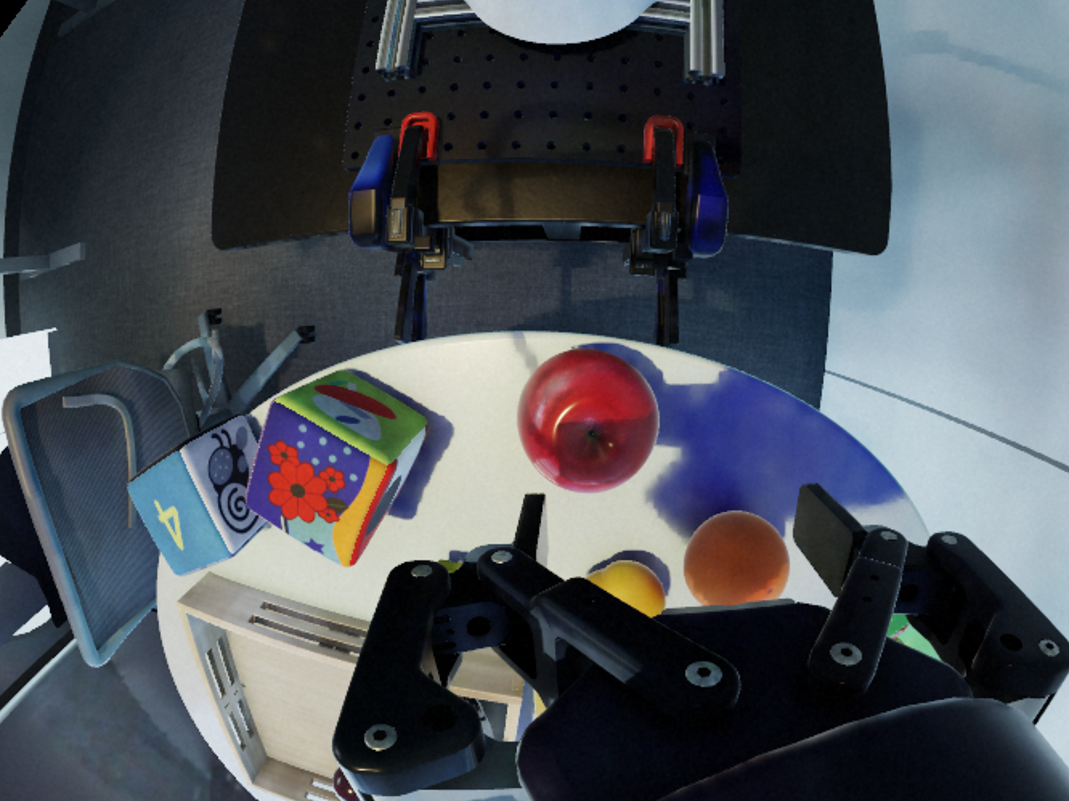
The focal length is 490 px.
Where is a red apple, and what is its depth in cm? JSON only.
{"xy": [605, 398], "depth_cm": 23.2}
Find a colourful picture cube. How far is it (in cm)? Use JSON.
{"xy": [360, 469], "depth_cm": 22.6}
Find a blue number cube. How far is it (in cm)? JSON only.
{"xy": [209, 482], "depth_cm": 23.9}
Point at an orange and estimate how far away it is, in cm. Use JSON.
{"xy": [755, 564], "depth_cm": 26.8}
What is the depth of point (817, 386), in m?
1.398
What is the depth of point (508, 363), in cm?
29.7
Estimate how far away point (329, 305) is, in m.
1.279
